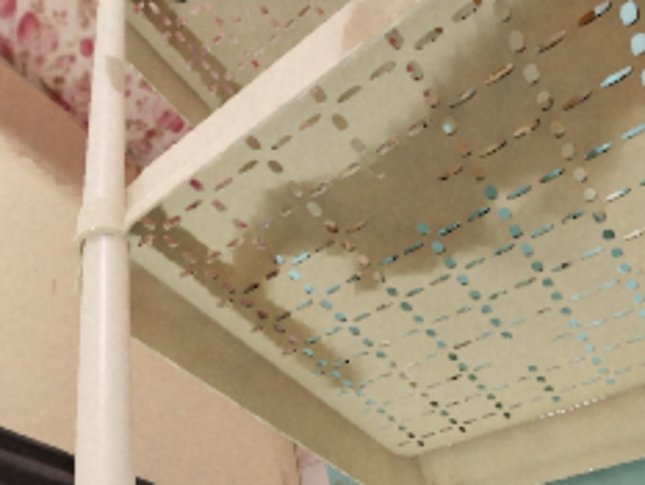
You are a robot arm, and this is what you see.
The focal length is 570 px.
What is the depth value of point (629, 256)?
Roughly 14.8 inches from the viewpoint.
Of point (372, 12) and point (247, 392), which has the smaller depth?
Point (372, 12), I think.
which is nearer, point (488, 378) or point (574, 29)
Point (574, 29) is closest.
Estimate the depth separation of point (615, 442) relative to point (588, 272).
3.6 inches, approximately.
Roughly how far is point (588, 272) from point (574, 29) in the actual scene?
Around 5.9 inches, point to point.
